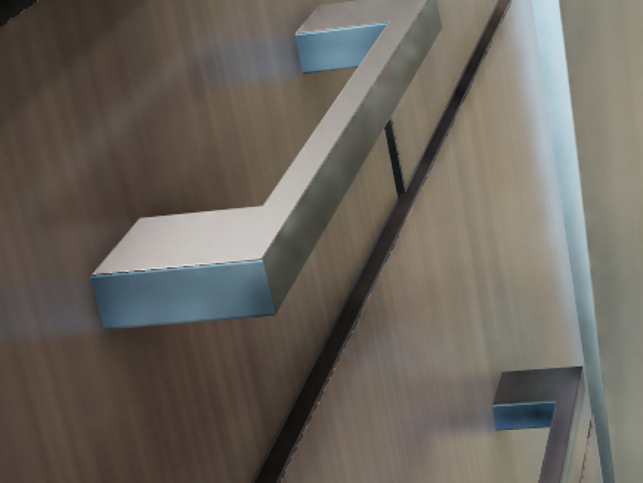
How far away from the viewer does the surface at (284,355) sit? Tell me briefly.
52.6 centimeters.

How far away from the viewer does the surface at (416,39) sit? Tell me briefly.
55.1 centimeters.

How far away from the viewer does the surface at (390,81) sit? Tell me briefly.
51.3 centimeters.

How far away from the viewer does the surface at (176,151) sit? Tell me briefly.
45.6 centimeters.

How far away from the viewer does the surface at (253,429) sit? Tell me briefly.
49.4 centimeters.

